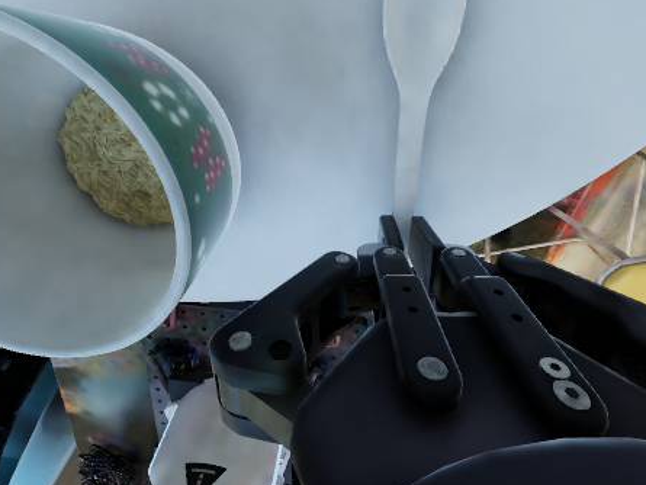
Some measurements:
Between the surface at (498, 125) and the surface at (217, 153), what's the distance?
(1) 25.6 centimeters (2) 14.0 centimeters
(2) 14.0 centimeters
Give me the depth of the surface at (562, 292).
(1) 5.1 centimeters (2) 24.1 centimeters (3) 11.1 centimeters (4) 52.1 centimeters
(3) 11.1 centimeters
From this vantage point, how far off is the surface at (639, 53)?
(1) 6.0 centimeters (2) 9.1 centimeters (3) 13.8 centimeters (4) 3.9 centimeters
(3) 13.8 centimeters
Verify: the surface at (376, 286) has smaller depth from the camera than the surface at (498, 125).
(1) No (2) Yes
(2) Yes
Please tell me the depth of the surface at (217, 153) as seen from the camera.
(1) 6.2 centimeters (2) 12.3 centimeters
(2) 12.3 centimeters
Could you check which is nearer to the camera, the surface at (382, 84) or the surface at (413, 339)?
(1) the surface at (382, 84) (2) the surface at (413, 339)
(2) the surface at (413, 339)
